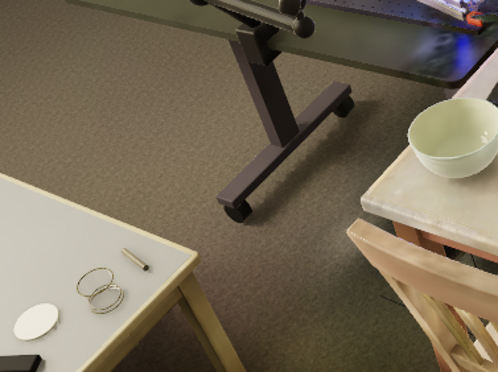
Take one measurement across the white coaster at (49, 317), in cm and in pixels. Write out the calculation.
Real size ≈ 9.7 cm
Opposite edges: (19, 339), (54, 305)
Size in the image = √((54 − 19)² + (339 − 305)²) = 49 px
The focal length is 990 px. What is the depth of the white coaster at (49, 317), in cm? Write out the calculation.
Distance from the camera = focal length × real size ÷ size in the image = 990 × 9.7 ÷ 49 = 196.0 cm
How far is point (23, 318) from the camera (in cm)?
205.7
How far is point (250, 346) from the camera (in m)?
2.476
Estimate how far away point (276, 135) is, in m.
2.833
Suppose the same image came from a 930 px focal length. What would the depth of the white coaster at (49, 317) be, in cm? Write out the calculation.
Distance from the camera = focal length × real size ÷ size in the image = 930 × 9.7 ÷ 49 = 184.1 cm
